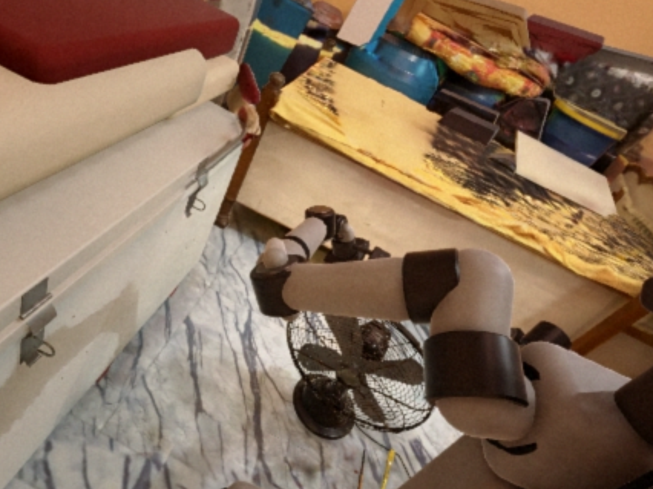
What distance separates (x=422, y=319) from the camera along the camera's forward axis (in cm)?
51.4

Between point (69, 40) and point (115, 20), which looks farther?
point (115, 20)

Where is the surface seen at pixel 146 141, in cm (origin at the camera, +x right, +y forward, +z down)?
(-44.2, 99.3, -25.3)

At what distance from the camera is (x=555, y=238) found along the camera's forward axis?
1.760m

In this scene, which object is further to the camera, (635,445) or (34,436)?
(34,436)

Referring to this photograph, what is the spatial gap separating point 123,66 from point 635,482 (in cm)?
98.8

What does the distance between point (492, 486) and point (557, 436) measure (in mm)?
105

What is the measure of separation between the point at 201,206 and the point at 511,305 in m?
0.994

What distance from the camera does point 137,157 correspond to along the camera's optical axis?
36.62 inches

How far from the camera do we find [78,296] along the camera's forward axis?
0.755 metres

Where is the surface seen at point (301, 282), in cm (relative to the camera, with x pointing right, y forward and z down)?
(-3.7, 57.7, 4.9)

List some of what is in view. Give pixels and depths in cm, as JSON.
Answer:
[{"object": "black wire fan cage", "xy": [347, 374], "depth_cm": 122.5}, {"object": "yellow black cover", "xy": [385, 135], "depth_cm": 185.4}]

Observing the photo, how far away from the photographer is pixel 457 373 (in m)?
0.436

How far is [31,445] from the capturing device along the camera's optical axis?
92.9cm

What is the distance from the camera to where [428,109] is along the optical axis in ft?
8.368

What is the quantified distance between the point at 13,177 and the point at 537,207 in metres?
1.930

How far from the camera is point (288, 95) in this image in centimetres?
168.4

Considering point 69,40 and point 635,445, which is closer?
point 635,445
